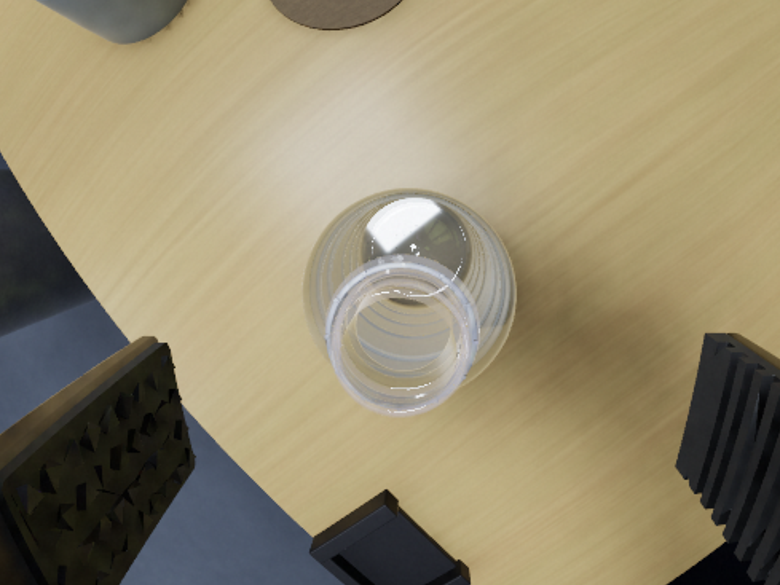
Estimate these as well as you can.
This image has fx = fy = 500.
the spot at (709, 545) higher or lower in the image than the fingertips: lower
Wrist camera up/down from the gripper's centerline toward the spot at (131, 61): up
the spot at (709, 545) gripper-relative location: right by 246 millimetres, then down by 265 millimetres, then forward by 220 millimetres
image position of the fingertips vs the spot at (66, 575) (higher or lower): higher
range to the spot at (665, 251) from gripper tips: 286 millimetres
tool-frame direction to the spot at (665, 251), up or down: down
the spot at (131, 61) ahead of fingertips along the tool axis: 249 millimetres
